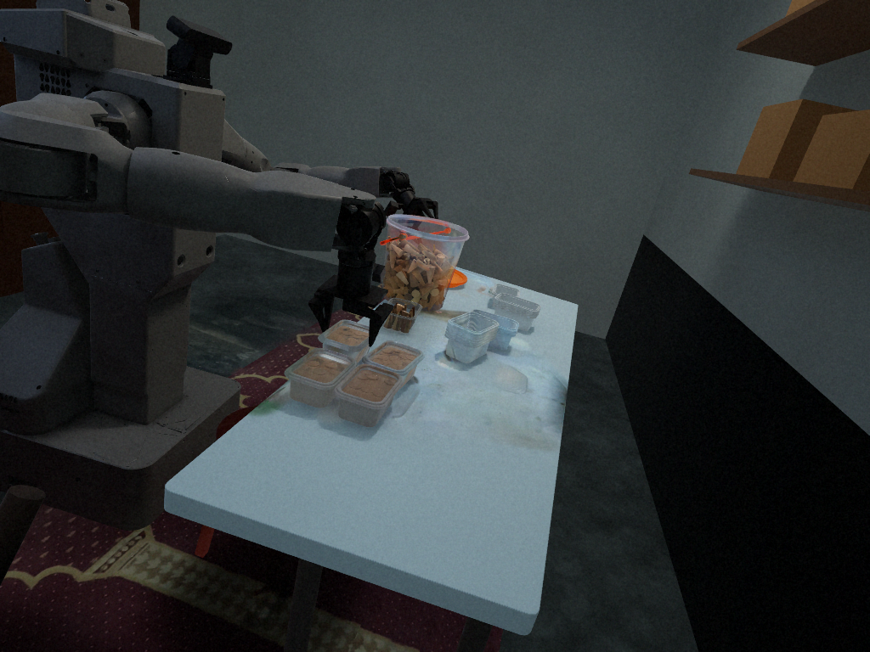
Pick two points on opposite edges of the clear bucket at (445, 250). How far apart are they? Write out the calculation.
Physical span ≈ 17.0 cm
Edges: (385, 252), (454, 271)
Apparent span = √((454 − 385)² + (271 − 252)²) = 72 px
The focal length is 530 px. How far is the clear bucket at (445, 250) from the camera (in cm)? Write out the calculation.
Distance = focal length × physical span / apparent span = 530 × 17.0 / 72 = 125.1 cm
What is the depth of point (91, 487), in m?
1.269
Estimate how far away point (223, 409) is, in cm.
157.3
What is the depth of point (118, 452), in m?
1.277
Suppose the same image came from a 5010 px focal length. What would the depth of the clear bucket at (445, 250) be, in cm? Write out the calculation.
Distance = focal length × physical span / apparent span = 5010 × 17.0 / 72 = 1182.9 cm
